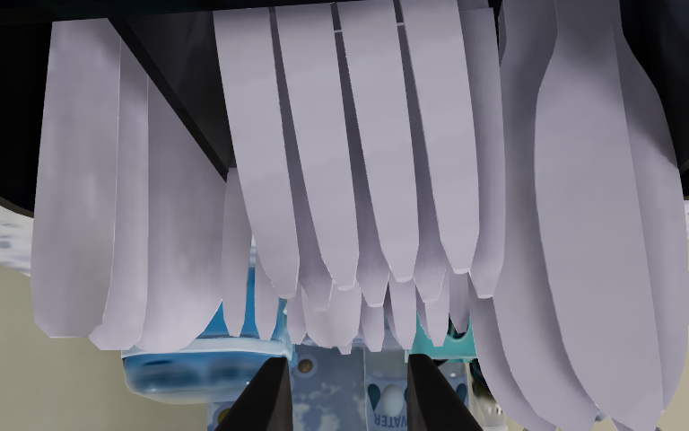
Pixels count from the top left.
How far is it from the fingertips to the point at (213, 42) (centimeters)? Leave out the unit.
6.4
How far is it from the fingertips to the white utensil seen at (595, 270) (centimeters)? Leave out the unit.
5.4
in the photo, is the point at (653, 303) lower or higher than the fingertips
higher
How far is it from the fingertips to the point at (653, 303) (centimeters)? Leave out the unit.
6.3
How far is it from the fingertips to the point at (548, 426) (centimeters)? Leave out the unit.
4.6
